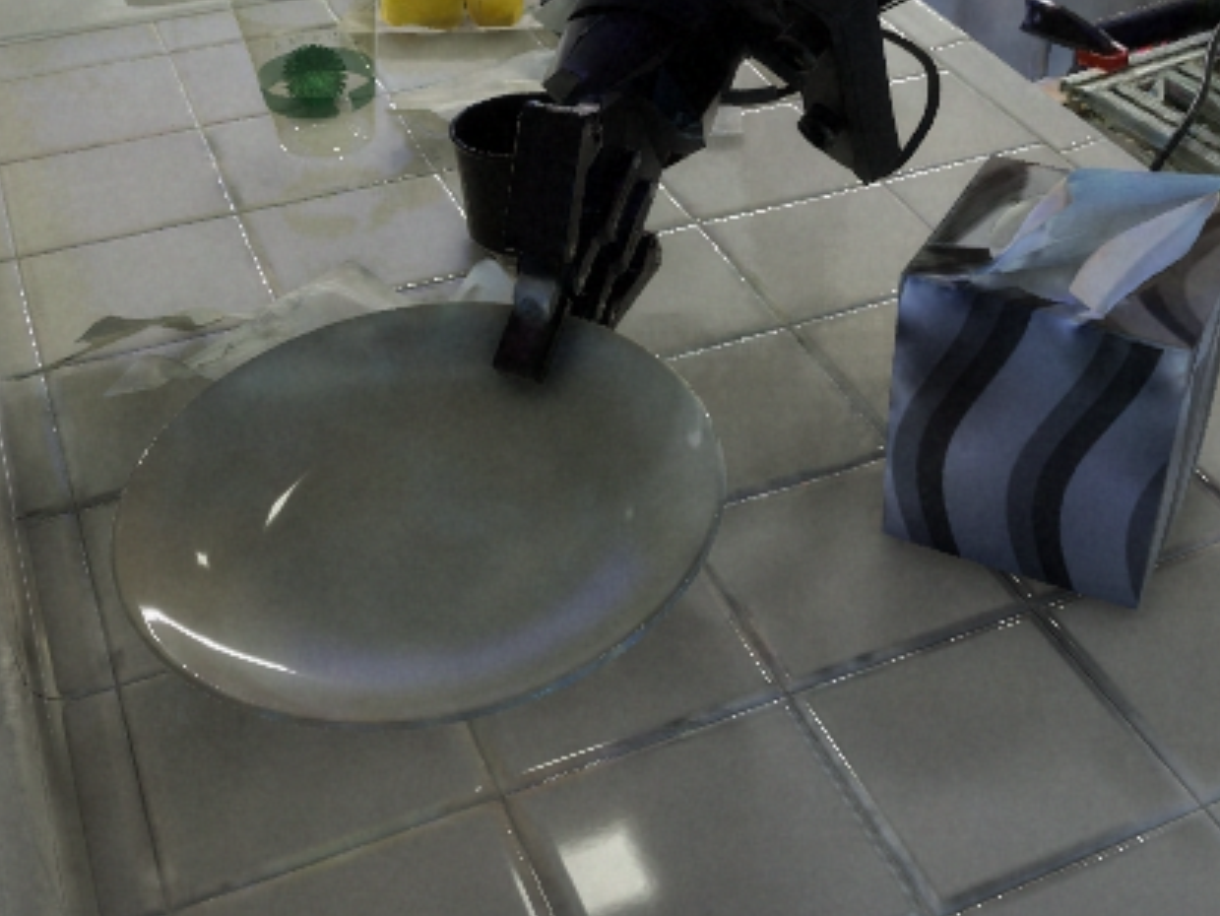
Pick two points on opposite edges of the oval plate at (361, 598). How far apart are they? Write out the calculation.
Real span: about 21.6 cm
Edges: (112, 577), (723, 455)
Apparent span = sqrt((723 - 112)^2 + (577 - 455)^2) = 623 px
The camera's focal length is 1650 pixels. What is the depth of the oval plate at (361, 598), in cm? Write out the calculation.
Distance from the camera = focal length * real span / apparent span = 1650 * 21.6 / 623 = 57.2 cm
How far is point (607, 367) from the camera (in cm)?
66.3
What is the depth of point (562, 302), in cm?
66.6
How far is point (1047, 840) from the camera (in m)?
0.571
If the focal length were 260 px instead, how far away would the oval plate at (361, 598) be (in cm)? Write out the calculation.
Distance from the camera = focal length * real span / apparent span = 260 * 21.6 / 623 = 9.0 cm
